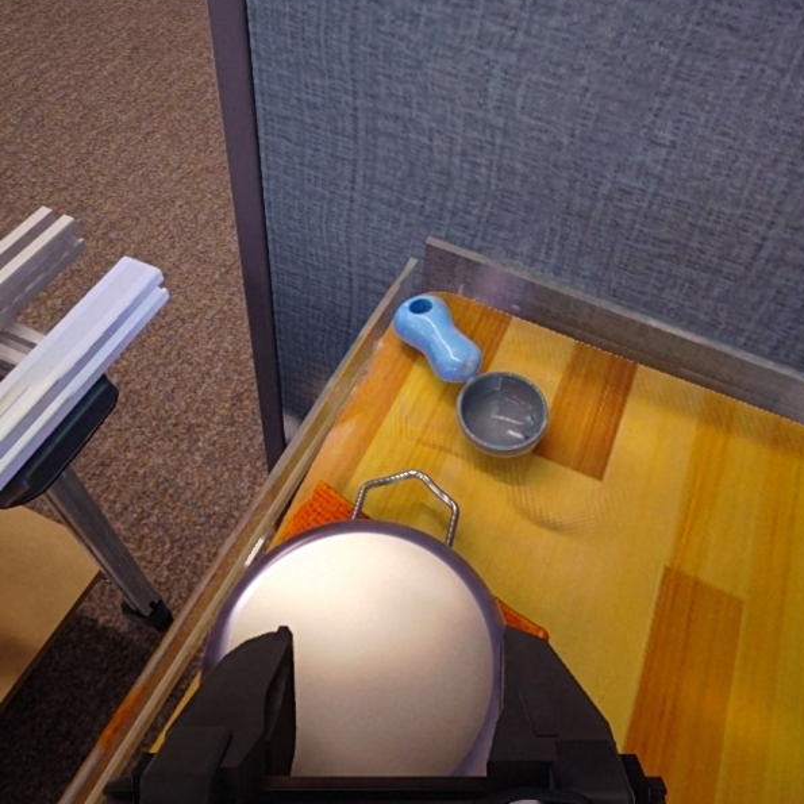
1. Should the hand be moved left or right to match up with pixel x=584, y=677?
I'm going with right.
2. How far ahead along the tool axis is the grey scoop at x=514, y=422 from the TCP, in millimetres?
128 mm more.
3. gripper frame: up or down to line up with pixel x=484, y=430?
In gripper coordinates, the vertical direction toward pixel x=484, y=430 is up.
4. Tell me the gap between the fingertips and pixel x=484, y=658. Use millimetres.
41 mm in a straight line.
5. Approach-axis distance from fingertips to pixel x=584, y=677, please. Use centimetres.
Looks like 6.4 cm.
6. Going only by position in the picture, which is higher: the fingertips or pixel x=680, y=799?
In the picture, the fingertips appear higher than pixel x=680, y=799.
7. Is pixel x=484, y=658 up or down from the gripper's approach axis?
To aim directly at pixel x=484, y=658, the end effector must shift, in its own frame, down.
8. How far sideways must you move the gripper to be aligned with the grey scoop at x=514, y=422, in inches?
Roughly 1.6 in to the right for the grey scoop at x=514, y=422.
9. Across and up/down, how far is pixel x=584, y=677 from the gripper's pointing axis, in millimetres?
In the end effector's frame, pointing the fingers straight at pixel x=584, y=677 calls for a shift of 58 mm to the right and 40 mm down.
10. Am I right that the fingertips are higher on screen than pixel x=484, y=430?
Nope.
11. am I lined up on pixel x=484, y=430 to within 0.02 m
Nope.
